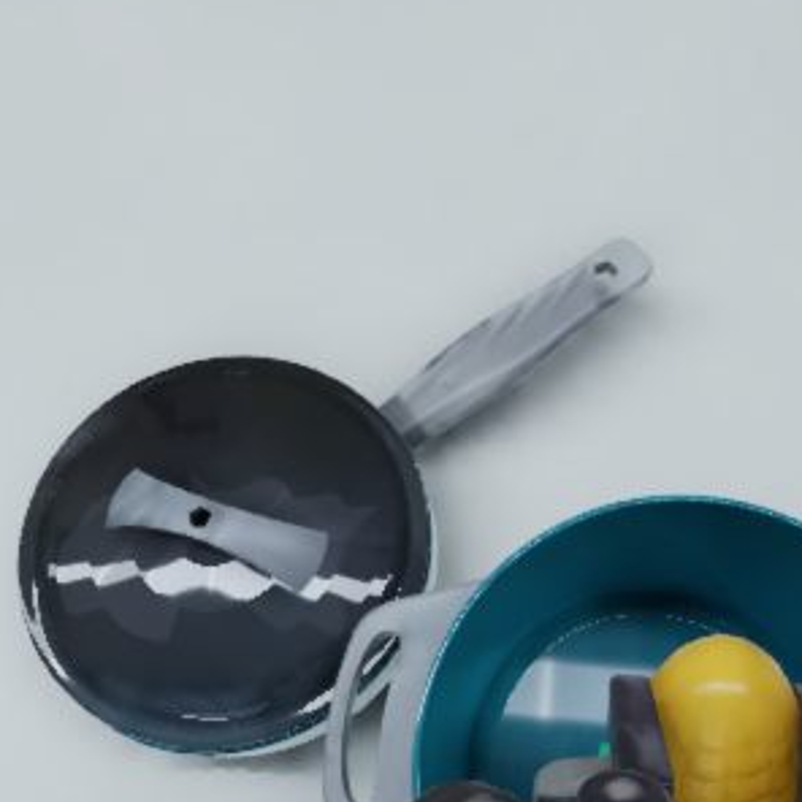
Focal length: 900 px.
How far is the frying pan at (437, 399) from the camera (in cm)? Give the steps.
Physical size: about 2.1 cm
Opposite edges: (496, 311), (536, 365)
Apparent size = sqrt((536 - 496)^2 + (365 - 311)^2) = 67 px
Depth = focal length * physical size / apparent size = 900 * 2.1 / 67 = 28.2 cm
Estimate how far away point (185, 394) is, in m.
0.260
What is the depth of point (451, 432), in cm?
29.3
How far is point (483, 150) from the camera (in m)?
0.329
